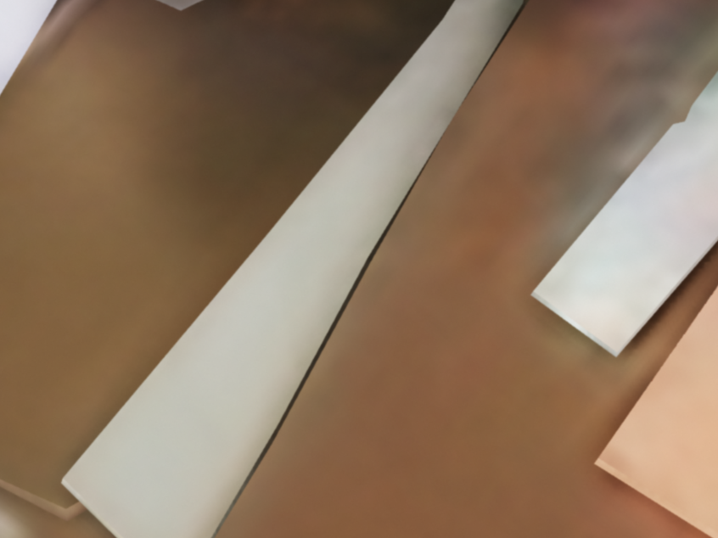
distance from pixel 541,335 to pixel 632,187, in centimetres? Roughly is fine.
Approx. 4 cm.
distance from pixel 341,58 to pixel 151,206, in centimetres? Roughly is fine.
Approx. 7 cm.
distance from the white label at 632,274 to pixel 13,297, in centimetres? Roughly is fine.
Approx. 17 cm.
distance from pixel 290,131 to pixel 309,57, in centimetres? Roughly is fine.
Approx. 3 cm.
What depth does the camera see pixel 541,335 at, in centimetres? Roughly is fine.
Approx. 74 cm.
When you look at this photo, can you tell me which of the two, pixel 341,58 or the white label at 632,274, is positioned farther away from the camera that took it?
Pixel 341,58.
